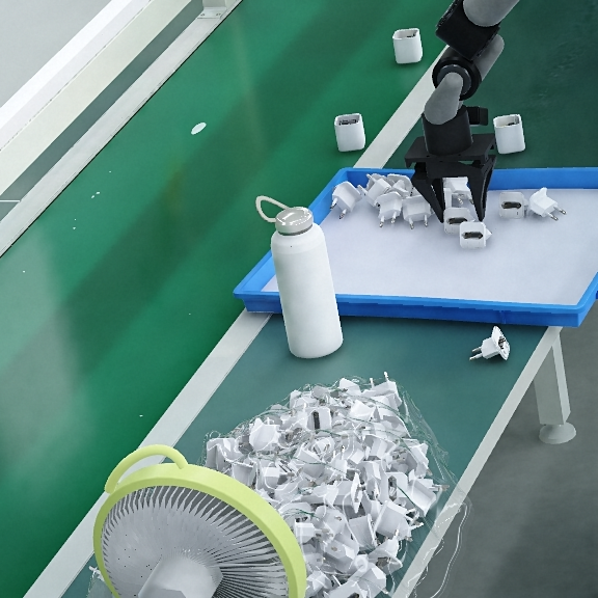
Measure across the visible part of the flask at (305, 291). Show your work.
Physical size ≈ 6.2 cm
Endpoints: (280, 296), (333, 286)
Size in the image = √((333 − 280)² + (296 − 286)²) = 54 px
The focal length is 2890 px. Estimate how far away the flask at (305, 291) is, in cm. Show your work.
Depth = focal length × physical size ÷ size in the image = 2890 × 6.2 ÷ 54 = 331.8 cm
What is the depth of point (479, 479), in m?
4.544
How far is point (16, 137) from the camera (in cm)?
297.3
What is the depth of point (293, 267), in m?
3.310
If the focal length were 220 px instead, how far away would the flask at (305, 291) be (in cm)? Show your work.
Depth = focal length × physical size ÷ size in the image = 220 × 6.2 ÷ 54 = 25.3 cm
